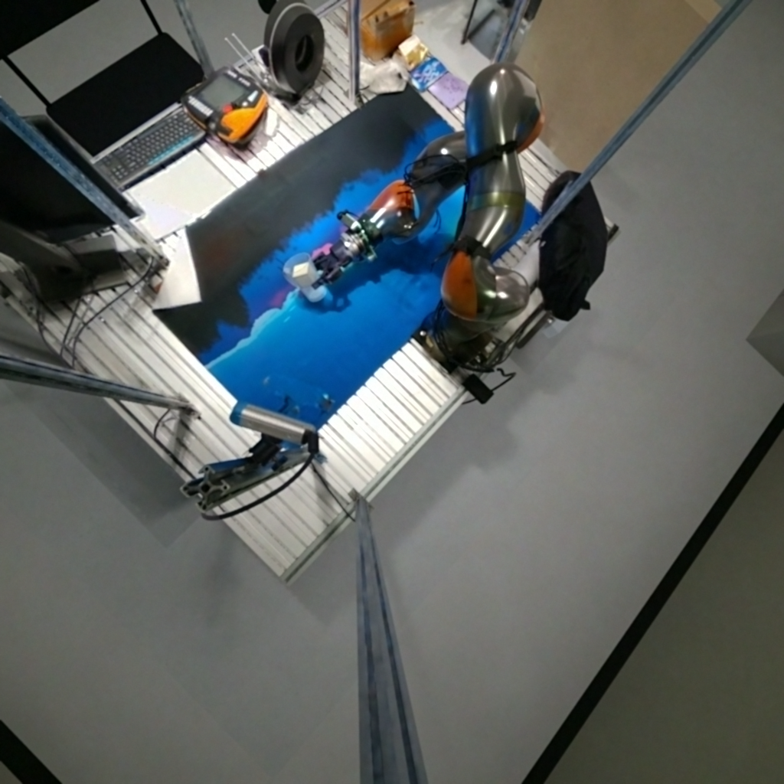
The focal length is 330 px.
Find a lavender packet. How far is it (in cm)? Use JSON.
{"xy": [449, 87], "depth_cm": 131.7}
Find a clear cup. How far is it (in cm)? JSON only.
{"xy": [306, 277], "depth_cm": 100.1}
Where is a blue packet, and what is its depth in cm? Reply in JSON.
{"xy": [426, 79], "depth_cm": 131.3}
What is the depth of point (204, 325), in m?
1.099
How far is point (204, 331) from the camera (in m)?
1.096
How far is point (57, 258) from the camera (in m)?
0.971
